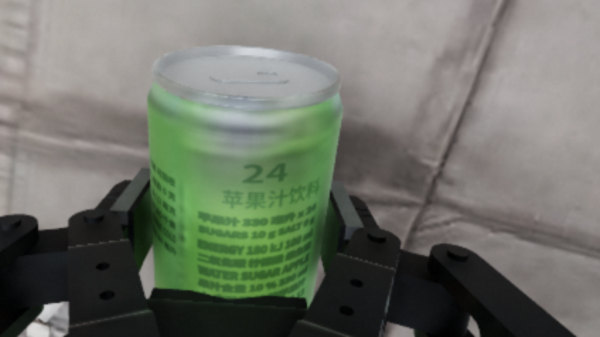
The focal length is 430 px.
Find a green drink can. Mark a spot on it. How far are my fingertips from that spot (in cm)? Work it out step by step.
Where the fingertips would meet: pixel (240, 203), depth ≈ 15.3 cm
Green drink can: pixel (256, 194), depth ≈ 10.9 cm
Forward = object depth - fingertip depth = 10.9 - 15.3 = -4.4 cm
Right of the fingertips ≈ 0.6 cm
Down from the fingertips ≈ -0.9 cm
Distance = √(forward² + right² + down²) = √((-4.4)² + 0.6² + (-0.9)²) = 4.5 cm
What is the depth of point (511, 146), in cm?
20.4
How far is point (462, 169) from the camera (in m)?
0.207
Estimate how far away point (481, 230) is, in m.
0.215
